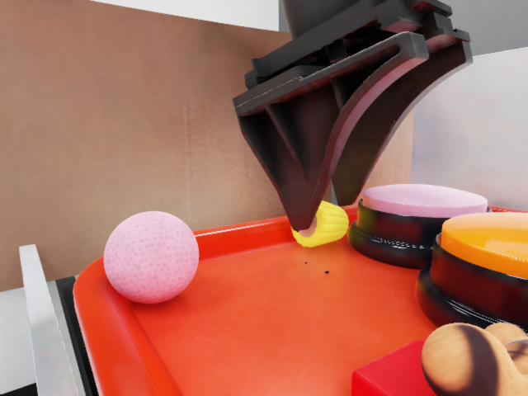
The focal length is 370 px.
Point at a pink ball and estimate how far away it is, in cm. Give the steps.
Location: (143, 253)
Opposite edges: (103, 257), (198, 257)
Size in pixels = 198 − 103 = 95 px
Real size ≈ 3.8 cm
Distance = focal length × real size ÷ size in pixels = 370 × 3.8 ÷ 95 = 14.8 cm
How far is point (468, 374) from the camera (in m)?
0.059
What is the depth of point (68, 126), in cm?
24.4
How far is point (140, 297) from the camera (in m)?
0.149
